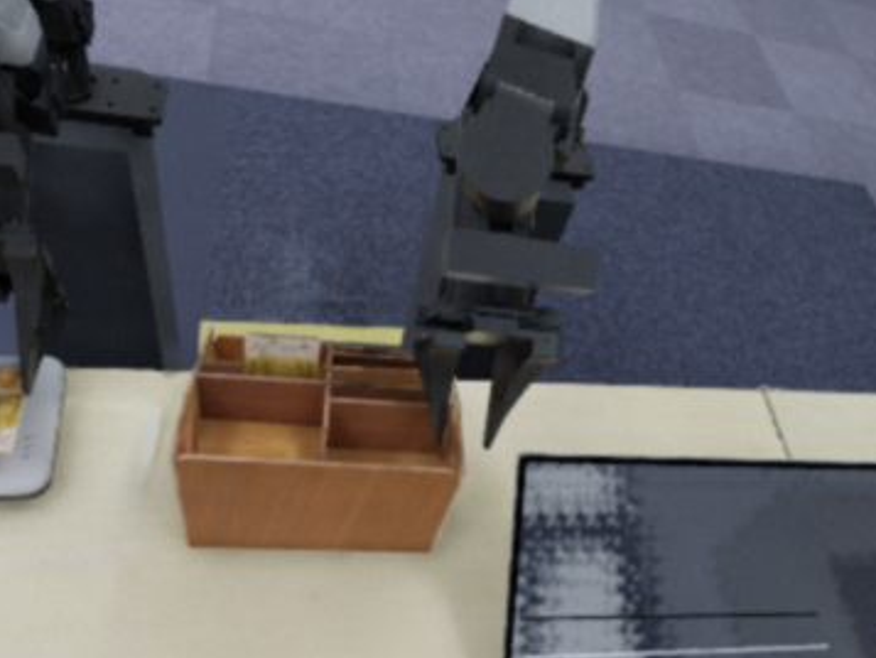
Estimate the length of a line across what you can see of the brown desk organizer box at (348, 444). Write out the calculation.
True size ≈ 20.3 cm
Endpoints: (174, 435), (463, 450)
Size in the image = √((463 - 174)² + (450 - 435)²) = 289 px
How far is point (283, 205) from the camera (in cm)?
186.2
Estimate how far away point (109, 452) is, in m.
0.64
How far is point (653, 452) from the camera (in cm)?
79.9
